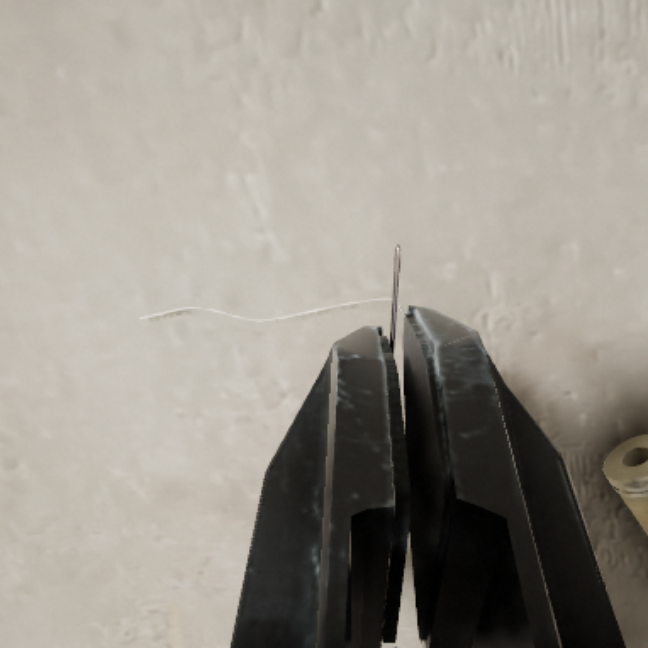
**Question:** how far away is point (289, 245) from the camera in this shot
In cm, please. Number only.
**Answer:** 14.6

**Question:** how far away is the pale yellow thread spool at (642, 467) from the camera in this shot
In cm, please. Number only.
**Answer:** 14.6

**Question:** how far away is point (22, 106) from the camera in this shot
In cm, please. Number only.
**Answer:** 14.2

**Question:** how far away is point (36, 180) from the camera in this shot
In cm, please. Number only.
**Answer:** 14.7

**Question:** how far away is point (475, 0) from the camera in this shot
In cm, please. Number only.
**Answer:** 12.9

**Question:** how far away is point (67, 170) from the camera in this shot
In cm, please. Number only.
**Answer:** 14.6

